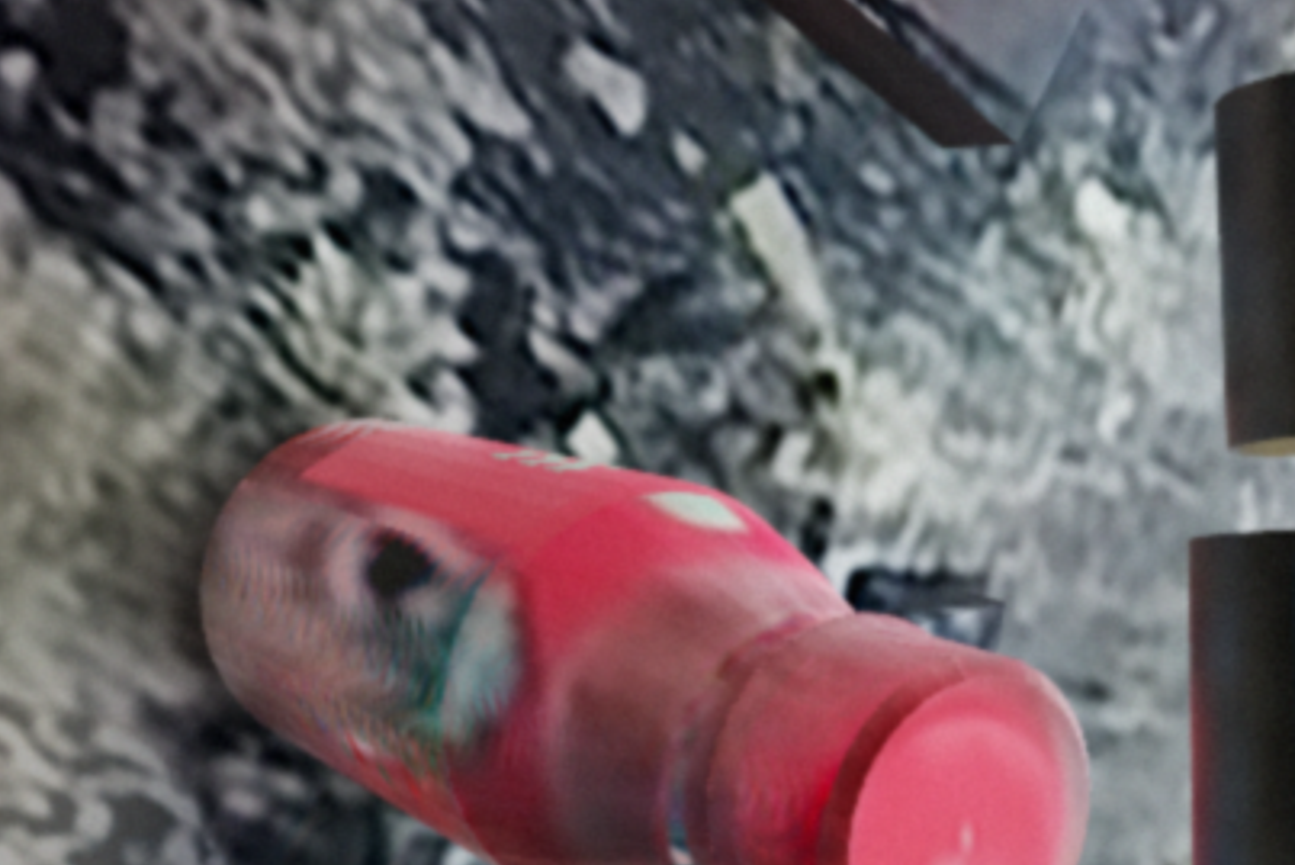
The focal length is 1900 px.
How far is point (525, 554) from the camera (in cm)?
23.2
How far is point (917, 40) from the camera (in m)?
0.349
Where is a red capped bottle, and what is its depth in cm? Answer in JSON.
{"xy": [589, 692], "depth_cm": 21.8}
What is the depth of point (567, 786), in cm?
22.1
